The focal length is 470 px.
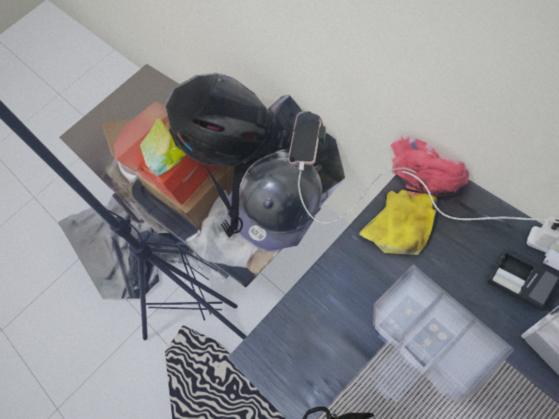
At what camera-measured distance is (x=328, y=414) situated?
2.089 ft

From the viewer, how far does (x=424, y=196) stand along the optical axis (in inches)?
37.79

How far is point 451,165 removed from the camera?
37.21 inches

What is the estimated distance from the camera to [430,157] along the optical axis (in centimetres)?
96.2

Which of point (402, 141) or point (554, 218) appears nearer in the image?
point (554, 218)

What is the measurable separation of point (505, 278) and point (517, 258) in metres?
0.045

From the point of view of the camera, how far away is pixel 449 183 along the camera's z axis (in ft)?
3.114

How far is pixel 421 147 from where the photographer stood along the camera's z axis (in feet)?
3.218

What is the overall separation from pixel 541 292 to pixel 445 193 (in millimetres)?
250

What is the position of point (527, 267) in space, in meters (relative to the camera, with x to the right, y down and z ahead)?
(0.458, 0.107, 0.873)

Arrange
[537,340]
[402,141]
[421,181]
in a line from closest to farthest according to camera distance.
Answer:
[537,340] → [421,181] → [402,141]

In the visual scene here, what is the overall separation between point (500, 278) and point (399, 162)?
0.306 m

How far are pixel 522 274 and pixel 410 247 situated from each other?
0.203 m

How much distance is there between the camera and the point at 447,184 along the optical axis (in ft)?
3.115

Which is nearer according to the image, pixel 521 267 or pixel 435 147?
pixel 521 267

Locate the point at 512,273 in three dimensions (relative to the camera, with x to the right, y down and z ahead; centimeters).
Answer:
(42.9, 11.8, 87.3)

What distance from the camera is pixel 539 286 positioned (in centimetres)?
84.1
